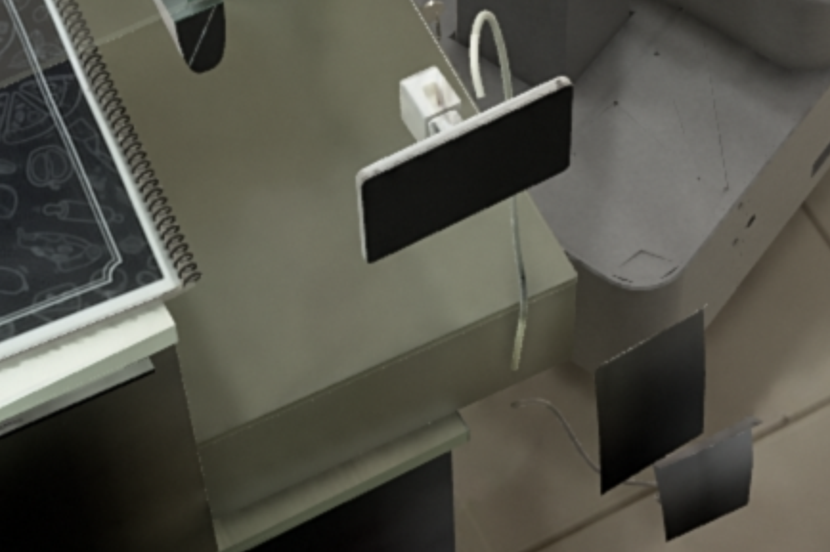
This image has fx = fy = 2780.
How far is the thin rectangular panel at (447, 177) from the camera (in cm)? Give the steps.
Actual size ≈ 12.2 cm
Edge pixels: (359, 220), (571, 118)
Size in the image = √((571 − 359)² + (220 − 118)²) = 235 px
Depth = focal length × actual size / size in the image = 2780 × 12.2 / 235 = 144.3 cm
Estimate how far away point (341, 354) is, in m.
1.580
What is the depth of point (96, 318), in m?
1.395
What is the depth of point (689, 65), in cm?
252.2
